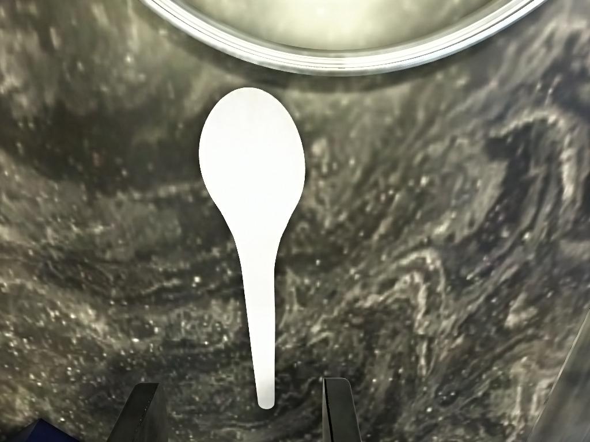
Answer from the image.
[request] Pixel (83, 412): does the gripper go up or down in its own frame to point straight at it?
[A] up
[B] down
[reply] B
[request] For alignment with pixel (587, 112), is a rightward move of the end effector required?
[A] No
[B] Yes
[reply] B
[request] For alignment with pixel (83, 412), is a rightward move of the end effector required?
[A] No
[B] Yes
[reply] A
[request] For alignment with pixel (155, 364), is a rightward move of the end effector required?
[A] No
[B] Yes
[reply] A
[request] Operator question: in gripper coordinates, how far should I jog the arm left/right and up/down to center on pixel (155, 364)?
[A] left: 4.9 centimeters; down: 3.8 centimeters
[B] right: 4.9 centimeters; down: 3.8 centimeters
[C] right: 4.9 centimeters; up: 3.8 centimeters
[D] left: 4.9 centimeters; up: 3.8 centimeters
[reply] A
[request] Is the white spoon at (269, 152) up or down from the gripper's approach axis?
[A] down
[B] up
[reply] B
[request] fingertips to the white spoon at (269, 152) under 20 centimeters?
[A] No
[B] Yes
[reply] B
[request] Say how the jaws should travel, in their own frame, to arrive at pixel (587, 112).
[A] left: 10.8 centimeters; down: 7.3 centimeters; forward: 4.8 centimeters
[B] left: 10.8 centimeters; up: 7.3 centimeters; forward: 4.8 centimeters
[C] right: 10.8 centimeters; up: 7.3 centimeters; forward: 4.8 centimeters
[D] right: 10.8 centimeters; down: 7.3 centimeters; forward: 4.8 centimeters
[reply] C
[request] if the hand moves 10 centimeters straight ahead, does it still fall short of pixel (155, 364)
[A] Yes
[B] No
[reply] B
